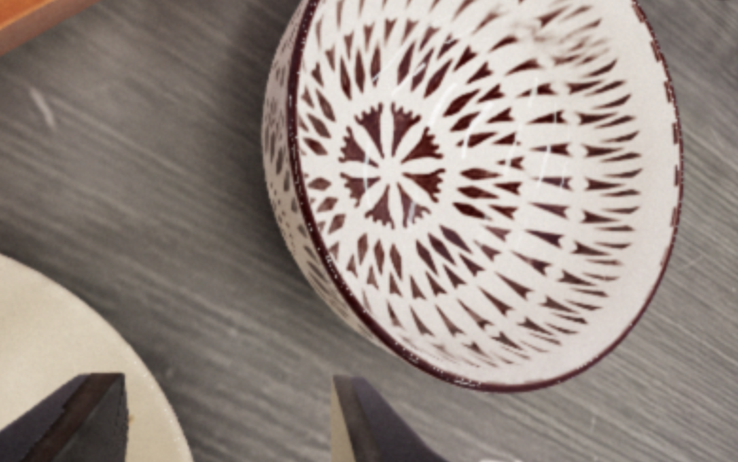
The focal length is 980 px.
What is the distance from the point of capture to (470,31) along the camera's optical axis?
0.264 metres

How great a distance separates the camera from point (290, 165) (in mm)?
193

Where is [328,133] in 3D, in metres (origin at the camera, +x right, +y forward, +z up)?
(-0.010, 0.251, 0.025)

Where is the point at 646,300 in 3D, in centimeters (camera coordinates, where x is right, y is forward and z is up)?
(6.7, 24.4, -1.7)

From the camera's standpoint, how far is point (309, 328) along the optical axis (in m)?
0.262

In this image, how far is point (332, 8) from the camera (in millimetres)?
233

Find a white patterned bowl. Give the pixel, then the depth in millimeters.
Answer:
[472, 122], 274 millimeters

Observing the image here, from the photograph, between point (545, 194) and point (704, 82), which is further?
point (704, 82)

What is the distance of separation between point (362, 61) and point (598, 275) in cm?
8.2

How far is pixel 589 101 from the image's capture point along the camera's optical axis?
10.54 inches

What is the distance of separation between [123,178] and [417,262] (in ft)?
0.259

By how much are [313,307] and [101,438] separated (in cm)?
14.4

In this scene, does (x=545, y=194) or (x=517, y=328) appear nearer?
(x=517, y=328)

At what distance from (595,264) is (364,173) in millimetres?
64

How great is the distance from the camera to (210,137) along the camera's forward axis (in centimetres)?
24.9

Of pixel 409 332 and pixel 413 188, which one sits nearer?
pixel 409 332

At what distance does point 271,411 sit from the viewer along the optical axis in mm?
254

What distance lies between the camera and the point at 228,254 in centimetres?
25.0
